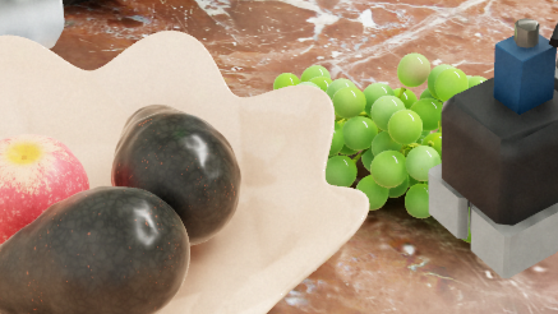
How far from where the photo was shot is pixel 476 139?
0.871 ft

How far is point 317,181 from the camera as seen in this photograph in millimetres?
498

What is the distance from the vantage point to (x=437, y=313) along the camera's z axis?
50.3 cm

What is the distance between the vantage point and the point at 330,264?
1.730 ft

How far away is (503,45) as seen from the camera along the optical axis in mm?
261

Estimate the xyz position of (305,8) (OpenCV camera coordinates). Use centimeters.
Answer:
(1.9, -10.8, 76.4)

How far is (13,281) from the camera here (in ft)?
1.435

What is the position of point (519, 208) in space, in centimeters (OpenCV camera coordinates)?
(6.1, 1.3, 27.0)

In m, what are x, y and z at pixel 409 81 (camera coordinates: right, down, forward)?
(0.069, -0.041, 0.562)

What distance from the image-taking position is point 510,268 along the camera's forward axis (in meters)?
0.278

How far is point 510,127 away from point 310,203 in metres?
0.232

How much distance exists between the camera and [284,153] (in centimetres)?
52.4

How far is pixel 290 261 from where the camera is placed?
1.513ft
